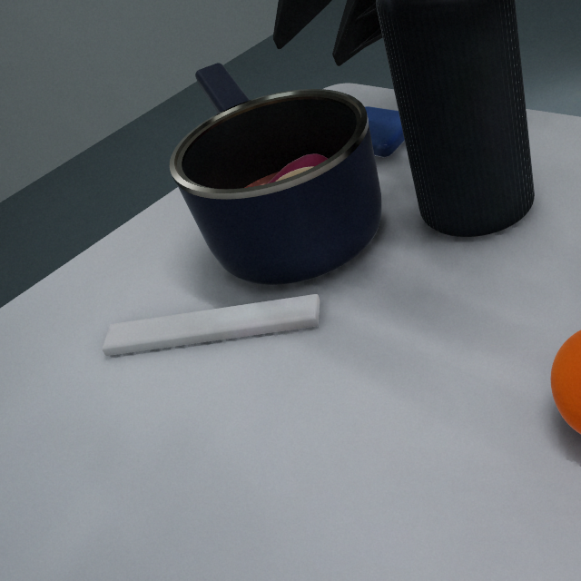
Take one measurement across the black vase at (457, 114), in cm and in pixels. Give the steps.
True span ≈ 9.4 cm
Edges: (400, 121), (525, 108)
Span in the image = √((525 - 400)² + (121 - 108)²) = 126 px
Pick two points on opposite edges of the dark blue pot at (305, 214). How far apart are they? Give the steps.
True span ≈ 17.2 cm
Edges: (170, 157), (381, 207)
Span in the image = √((381 - 170)² + (207 - 157)²) = 217 px
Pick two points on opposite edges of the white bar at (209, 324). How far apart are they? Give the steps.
True span ≈ 17.0 cm
Edges: (105, 340), (319, 309)
Span in the image = √((319 - 105)² + (340 - 309)²) = 216 px
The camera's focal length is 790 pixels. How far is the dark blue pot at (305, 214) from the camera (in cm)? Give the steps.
Distance = focal length × true span / span in the image = 790 × 17.2 / 217 = 62.6 cm
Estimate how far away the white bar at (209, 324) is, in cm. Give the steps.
Distance = focal length × true span / span in the image = 790 × 17.0 / 216 = 62.2 cm
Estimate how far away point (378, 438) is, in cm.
49.0
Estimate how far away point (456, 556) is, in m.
0.42
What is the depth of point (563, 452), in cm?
45.4
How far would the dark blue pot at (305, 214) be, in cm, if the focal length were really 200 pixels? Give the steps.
Distance = focal length × true span / span in the image = 200 × 17.2 / 217 = 15.9 cm
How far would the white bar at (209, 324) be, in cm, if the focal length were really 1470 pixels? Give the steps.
Distance = focal length × true span / span in the image = 1470 × 17.0 / 216 = 115.7 cm
